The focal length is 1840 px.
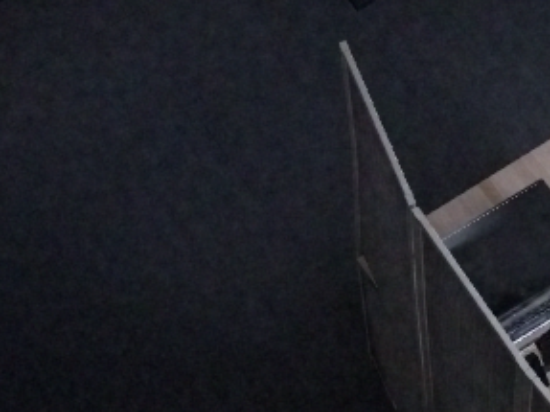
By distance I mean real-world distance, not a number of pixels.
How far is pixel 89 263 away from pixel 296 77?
2.920ft

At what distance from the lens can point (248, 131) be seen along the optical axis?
5.78 meters

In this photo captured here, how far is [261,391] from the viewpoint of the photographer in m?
5.39

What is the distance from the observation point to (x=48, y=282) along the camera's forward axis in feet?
18.41

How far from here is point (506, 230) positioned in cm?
443.7

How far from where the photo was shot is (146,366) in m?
5.46

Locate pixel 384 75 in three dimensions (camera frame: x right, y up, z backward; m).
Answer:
(0.343, 0.409, -5.826)

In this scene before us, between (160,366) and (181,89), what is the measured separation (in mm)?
950

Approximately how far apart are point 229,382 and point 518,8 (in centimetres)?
153.4

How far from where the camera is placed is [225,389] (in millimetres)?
5399

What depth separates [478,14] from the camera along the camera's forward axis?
5894mm

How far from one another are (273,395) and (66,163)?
103.5 centimetres

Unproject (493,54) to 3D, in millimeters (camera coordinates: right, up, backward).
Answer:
(684, 473, -5822)

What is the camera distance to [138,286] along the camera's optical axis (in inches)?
219.58

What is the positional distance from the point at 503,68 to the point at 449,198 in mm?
483

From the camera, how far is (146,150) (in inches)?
227.85

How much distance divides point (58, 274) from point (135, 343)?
1.120 ft

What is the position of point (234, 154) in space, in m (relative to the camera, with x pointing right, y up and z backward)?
(-0.125, 0.161, -5.751)
